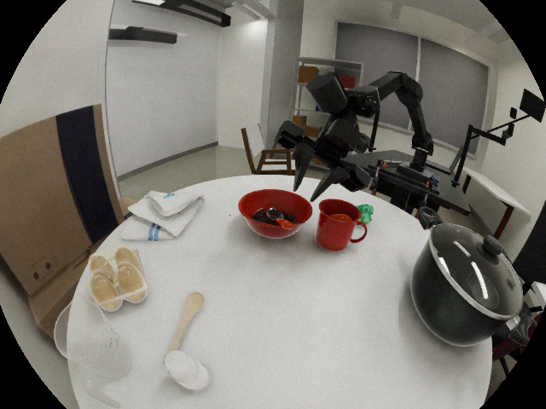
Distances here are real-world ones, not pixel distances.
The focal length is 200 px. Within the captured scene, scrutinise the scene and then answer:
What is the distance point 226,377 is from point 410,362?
0.844 ft

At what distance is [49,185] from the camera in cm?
34.4

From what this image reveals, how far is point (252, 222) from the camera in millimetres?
386

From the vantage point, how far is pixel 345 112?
1.126 feet

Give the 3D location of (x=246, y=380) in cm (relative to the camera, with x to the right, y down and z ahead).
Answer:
(-3.1, 21.2, 17.4)

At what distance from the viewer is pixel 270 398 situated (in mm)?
154

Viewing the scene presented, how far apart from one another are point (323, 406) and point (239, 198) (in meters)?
0.524

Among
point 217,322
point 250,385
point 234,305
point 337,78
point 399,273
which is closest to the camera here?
point 250,385

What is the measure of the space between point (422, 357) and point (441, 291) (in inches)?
4.28

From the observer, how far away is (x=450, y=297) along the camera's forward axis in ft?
0.587

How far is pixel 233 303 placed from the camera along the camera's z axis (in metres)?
0.276

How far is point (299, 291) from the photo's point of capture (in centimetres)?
30.6

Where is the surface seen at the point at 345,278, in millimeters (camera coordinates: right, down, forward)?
(132, 135, 334)

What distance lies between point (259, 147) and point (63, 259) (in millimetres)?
1854

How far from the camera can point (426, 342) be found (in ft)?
0.649

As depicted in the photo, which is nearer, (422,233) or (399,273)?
(399,273)

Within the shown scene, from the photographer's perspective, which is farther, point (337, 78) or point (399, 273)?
point (399, 273)
